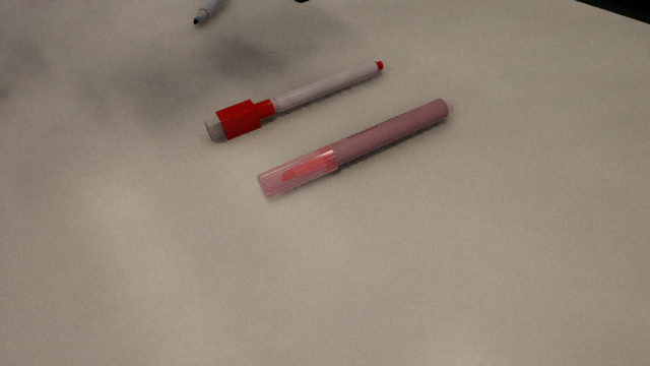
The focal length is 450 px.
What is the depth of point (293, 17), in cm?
35.8
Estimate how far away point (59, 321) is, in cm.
19.1
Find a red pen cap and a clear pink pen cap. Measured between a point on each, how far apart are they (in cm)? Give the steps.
Red pen cap: at (229, 118), depth ≈ 25.1 cm
Clear pink pen cap: at (301, 173), depth ≈ 21.9 cm
Gap across the image ≈ 5.2 cm
Depth gap = 25.1 - 21.9 = 3.2 cm
Distance = √(gap across the image² + depth gap²) = √(5.2² + 3.2²) = 6.1 cm
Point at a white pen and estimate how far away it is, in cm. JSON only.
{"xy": [205, 8], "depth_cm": 36.8}
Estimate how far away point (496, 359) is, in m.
0.159
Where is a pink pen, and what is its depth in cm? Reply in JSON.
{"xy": [387, 132], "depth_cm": 23.4}
